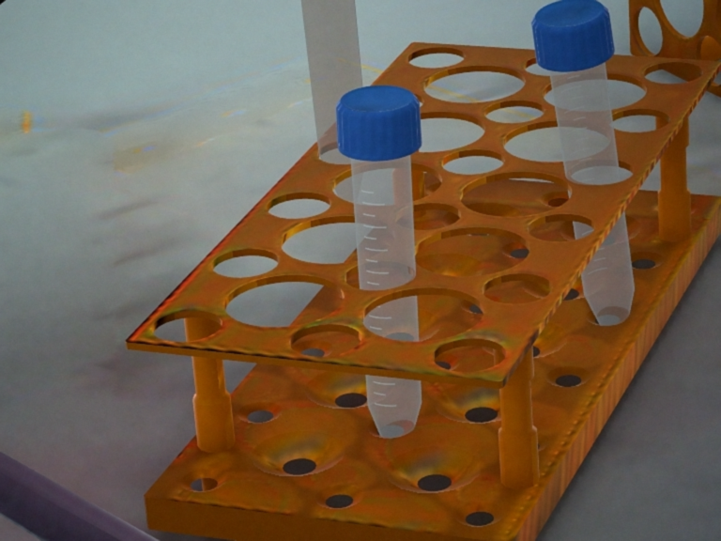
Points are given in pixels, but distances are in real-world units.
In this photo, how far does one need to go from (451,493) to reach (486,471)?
0.047 ft

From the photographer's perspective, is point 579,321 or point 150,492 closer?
point 150,492

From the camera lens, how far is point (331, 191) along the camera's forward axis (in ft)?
2.585

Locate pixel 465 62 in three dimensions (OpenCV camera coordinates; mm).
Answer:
(32, -64, 872)

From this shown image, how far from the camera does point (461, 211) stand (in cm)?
76.9

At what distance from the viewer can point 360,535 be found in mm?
710

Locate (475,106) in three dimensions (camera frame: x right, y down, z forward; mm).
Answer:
(34, -48, 838)

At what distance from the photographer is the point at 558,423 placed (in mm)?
749

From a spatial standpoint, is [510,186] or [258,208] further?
[510,186]

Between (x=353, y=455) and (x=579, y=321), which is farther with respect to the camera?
(x=579, y=321)

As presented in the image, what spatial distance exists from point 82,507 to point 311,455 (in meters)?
0.374

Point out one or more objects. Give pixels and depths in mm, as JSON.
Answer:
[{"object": "orange rack", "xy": [528, 488], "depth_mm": 719}, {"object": "blue capped test tube", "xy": [377, 208], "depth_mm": 719}]

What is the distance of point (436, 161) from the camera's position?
80.2 cm

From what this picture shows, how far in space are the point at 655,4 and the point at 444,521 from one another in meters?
0.348

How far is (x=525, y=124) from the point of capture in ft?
2.698

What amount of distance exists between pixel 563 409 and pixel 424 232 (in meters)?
0.060

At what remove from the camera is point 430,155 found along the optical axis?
806mm

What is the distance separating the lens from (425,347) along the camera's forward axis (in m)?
0.696
